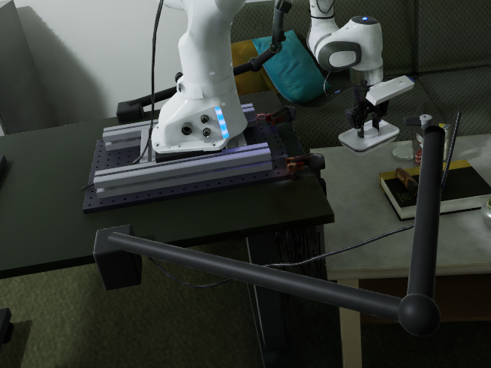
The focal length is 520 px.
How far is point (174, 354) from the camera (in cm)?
164.7
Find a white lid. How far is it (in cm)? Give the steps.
Location: (372, 133)
Edges: (345, 147), (394, 125)
Size in the image = √((394 - 345)² + (147 - 125)²) = 54 px
Physical size ≈ 16.4 cm
Distance from the camera = focal length · physical size / size in the image = 520 · 16.4 / 54 = 157.9 cm
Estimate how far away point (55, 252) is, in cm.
101.0
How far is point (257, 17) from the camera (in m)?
2.22
